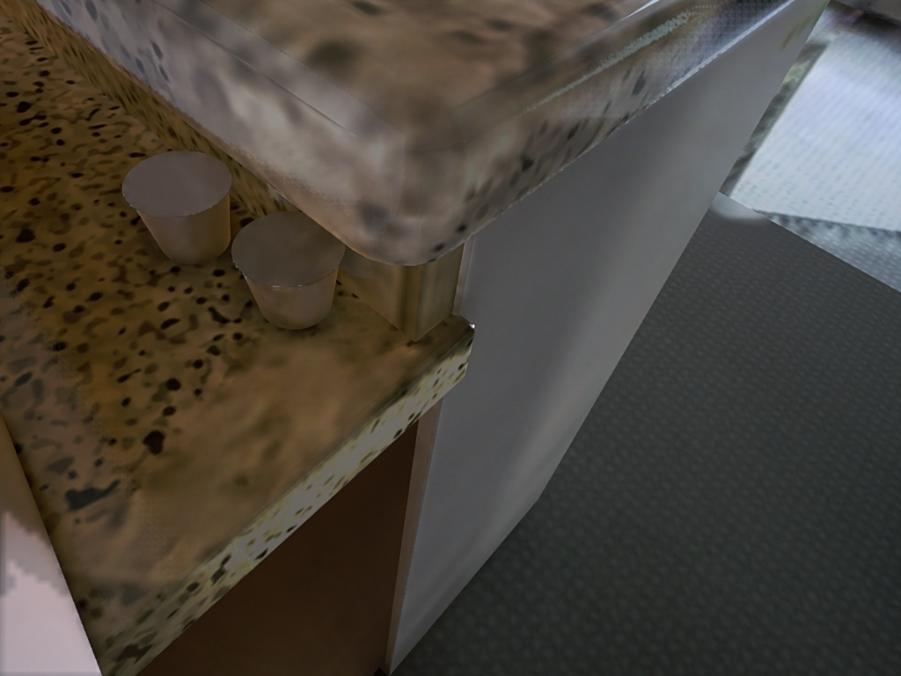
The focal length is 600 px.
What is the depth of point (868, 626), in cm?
100.7
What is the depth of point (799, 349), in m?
1.366
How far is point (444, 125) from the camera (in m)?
0.091
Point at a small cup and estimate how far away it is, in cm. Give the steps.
Location: (302, 251)
Edges: (267, 214), (324, 316)
Apparent span = √((324 - 267)² + (316 - 214)²) = 117 px
Actual span ≈ 3.8 cm
Depth = focal length · actual span / apparent span = 600 · 3.8 / 117 = 19.5 cm
